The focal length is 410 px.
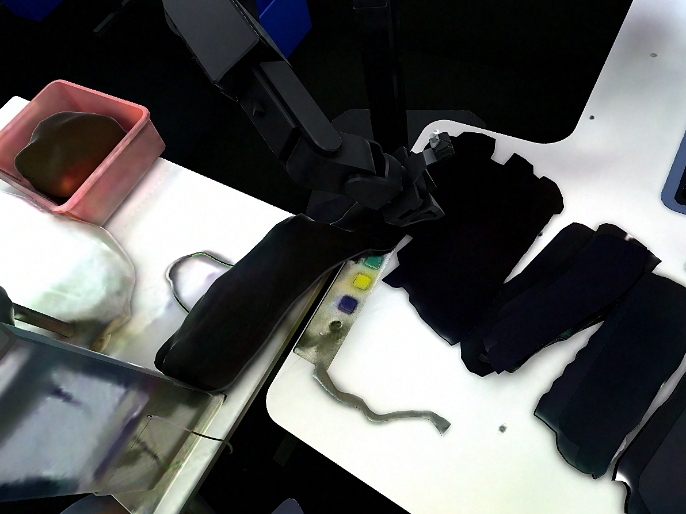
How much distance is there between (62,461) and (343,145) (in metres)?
0.496

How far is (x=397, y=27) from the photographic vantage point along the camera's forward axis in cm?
104.5

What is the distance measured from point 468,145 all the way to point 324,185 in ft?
1.375

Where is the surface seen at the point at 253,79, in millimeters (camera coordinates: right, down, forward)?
(-114, -225, 514)

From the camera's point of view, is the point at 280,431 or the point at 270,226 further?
the point at 280,431

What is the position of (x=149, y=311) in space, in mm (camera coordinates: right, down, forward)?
(-387, 109, 806)

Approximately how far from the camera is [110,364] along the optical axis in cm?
46.4

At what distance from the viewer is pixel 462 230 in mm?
729

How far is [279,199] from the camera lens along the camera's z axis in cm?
189.3

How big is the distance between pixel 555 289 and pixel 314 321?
0.397m

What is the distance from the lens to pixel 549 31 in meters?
2.033

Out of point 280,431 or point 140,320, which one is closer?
point 140,320

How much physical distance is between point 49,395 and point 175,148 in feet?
6.564

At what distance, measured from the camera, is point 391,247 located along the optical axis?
75.5 cm

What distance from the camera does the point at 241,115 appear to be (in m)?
2.185

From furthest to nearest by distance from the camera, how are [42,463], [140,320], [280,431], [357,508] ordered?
[280,431] > [357,508] > [140,320] > [42,463]

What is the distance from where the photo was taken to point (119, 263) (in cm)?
82.7
